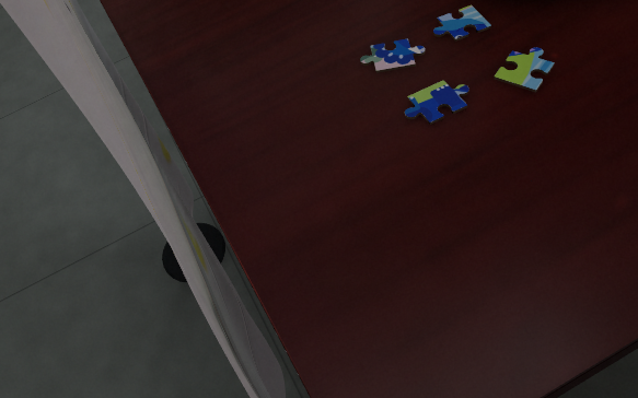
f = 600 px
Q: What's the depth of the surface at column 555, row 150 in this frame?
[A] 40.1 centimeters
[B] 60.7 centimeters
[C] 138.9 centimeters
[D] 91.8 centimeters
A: [A]
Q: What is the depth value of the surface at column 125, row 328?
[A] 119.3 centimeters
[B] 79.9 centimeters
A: [A]
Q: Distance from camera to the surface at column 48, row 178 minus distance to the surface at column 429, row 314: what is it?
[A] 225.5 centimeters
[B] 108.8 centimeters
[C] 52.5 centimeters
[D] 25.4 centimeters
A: [B]
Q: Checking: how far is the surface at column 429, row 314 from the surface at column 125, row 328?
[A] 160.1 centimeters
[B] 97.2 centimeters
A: [B]
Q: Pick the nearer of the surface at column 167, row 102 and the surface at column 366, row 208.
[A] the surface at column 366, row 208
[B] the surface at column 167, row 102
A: [A]
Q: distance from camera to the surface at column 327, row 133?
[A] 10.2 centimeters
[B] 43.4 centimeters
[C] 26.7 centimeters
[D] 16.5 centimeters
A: [B]
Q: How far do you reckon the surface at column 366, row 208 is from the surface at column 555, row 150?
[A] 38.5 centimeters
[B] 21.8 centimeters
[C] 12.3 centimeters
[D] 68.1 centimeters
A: [C]
